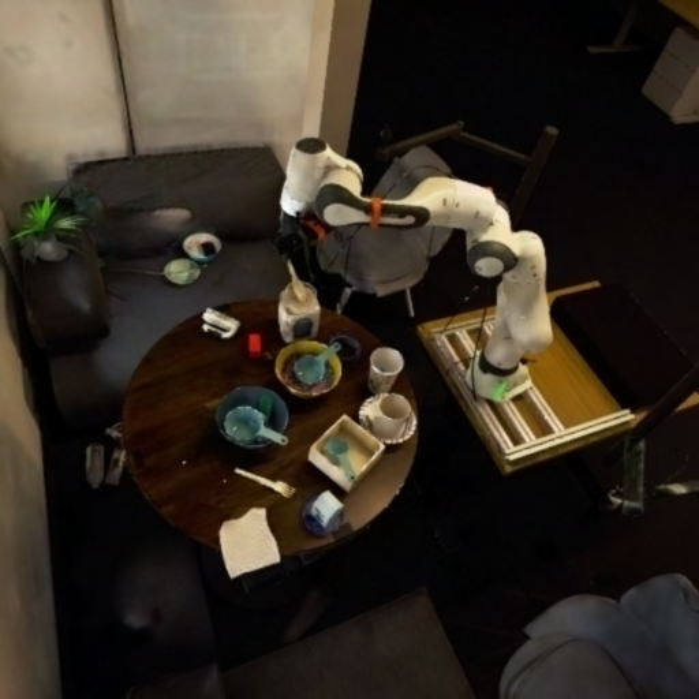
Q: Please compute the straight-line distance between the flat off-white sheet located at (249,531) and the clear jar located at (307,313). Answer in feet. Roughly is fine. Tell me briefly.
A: Close to 2 ft.
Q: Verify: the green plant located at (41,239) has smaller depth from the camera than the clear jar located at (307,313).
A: no
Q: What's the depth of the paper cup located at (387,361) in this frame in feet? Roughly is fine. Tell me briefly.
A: Roughly 5 ft from the viewpoint.
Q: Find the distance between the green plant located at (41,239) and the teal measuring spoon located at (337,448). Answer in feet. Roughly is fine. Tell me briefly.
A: Somewhere around 5 ft.
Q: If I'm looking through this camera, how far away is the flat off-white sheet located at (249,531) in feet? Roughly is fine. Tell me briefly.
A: Close to 4 ft.
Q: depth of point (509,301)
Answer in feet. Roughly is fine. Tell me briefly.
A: Roughly 5 ft from the viewpoint.
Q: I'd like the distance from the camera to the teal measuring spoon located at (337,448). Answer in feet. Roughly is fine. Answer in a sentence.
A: It's roughly 5 ft from the lens.
